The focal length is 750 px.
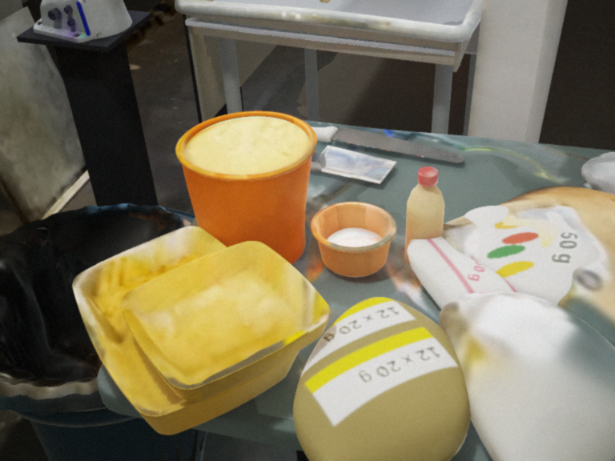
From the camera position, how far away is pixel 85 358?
151.8cm

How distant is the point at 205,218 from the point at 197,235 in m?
0.042

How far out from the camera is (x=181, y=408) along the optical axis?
2.769 ft

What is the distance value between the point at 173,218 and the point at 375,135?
0.430 m

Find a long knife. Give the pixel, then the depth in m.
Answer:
(377,139), 1.401 m

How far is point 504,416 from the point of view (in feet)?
2.689

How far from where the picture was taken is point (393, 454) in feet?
2.649

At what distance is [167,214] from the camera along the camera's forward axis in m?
1.487

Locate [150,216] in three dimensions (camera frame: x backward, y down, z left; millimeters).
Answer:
(-1511, -28, 316)

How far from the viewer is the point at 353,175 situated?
1.314 metres

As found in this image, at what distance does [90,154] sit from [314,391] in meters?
1.230

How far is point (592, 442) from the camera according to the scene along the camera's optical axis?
81.1cm

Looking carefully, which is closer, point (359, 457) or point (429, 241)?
point (359, 457)

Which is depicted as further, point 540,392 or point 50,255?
point 50,255

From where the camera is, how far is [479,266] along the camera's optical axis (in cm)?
103.7

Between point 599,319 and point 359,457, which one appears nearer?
point 359,457

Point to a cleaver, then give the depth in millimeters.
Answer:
[367,166], 1330 millimeters

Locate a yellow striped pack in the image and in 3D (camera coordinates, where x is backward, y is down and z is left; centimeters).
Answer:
(388, 378), at (-85.8, 17.0, -9.3)

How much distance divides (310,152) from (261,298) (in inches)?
8.62

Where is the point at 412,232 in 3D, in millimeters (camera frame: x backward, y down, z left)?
(-1094, 3, -154)
